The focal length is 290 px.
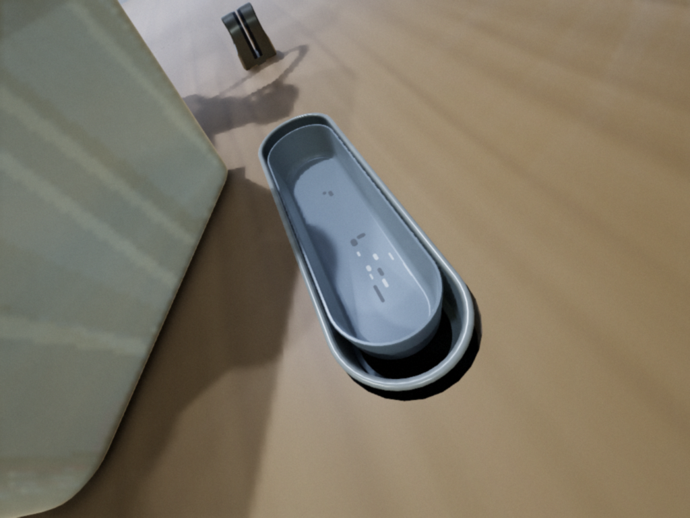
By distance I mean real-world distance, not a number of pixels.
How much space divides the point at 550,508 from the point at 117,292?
178 millimetres

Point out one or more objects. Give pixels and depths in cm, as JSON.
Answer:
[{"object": "grey clip", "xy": [261, 44], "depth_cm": 32.5}, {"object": "grey oval tray", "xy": [364, 249], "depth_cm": 18.2}]

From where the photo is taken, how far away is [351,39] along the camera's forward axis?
30.2 cm

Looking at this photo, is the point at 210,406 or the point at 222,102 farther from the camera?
the point at 222,102

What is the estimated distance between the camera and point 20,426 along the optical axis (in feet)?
0.328

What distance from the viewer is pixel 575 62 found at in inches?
7.08

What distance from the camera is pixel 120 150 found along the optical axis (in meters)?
0.141

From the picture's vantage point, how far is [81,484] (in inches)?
4.70

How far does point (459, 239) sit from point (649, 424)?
0.083 metres

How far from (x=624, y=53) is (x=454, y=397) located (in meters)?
0.221

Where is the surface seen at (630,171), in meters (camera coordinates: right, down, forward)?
(0.126, -0.038, 0.129)

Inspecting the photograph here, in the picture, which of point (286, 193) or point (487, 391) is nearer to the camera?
point (487, 391)

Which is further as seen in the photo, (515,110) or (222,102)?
(222,102)

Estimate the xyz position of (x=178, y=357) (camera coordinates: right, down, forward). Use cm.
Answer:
(-8.3, 4.9, 14.7)

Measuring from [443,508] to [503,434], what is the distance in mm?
28

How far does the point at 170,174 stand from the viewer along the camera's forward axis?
16.8 centimetres

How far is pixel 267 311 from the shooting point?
0.145 m

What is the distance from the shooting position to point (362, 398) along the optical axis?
0.110m
